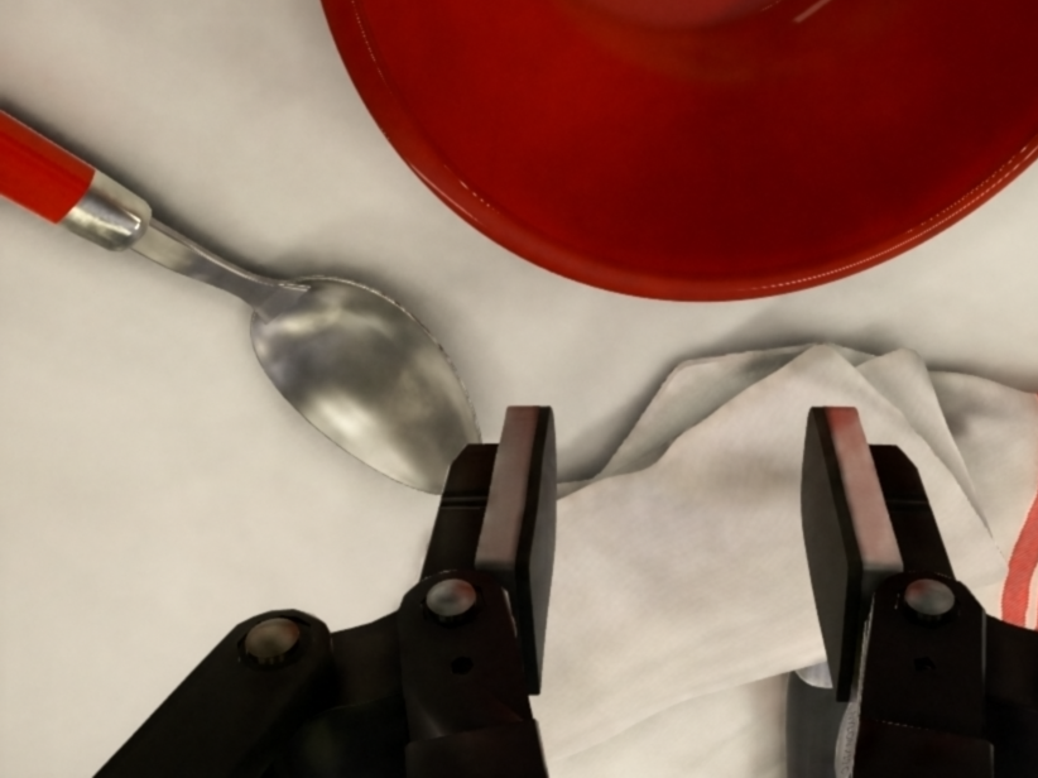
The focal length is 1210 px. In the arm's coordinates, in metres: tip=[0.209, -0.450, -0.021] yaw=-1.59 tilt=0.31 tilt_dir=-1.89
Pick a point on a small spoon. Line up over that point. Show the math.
Small spoon: pixel (326, 346)
Where the gripper would land: (571, 230)
Offset right in the image ≈ -0.049 m
Offset up in the image ≈ -0.052 m
Image right, in the arm's axes = (cos(yaw), sin(yaw)) = (cos(-1.59), sin(-1.59)) = (-0.019, -1.000)
Image up, in the arm's axes = (-sin(yaw), cos(yaw)) = (1.000, -0.019)
Move = offset right × image right + offset up × image up = -0.049 × (-0.019, -1.000) + (-0.052) × (1.000, -0.019) = (-0.051, 0.050) m
New position = tip + move = (0.209, -0.450) + (-0.051, 0.050) = (0.158, -0.400) m
Distance to move = √((-0.051)² + 0.050²) = 0.071 m
Lined up to begin with (within 0.02 m)? 0.071 ≥ 0.02, so no
